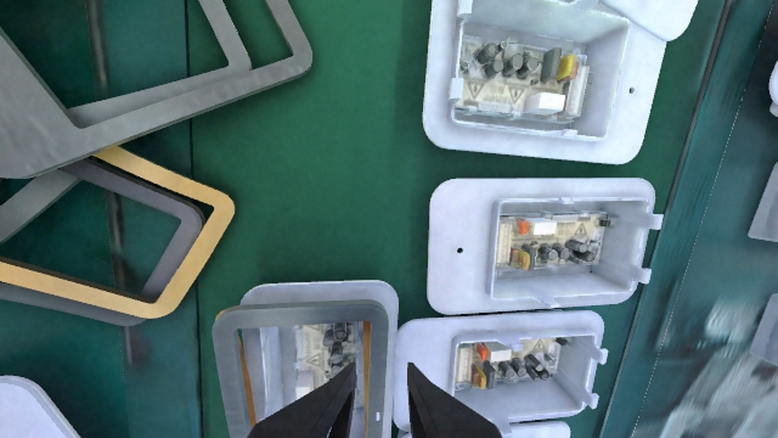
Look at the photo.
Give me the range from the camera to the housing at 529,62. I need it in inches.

6.5 in

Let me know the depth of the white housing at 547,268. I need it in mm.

215 mm

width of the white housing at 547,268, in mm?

103 mm

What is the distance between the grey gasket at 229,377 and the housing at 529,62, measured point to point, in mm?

270 mm

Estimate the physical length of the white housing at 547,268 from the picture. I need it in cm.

16.7 cm

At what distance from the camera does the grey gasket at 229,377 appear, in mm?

144 mm

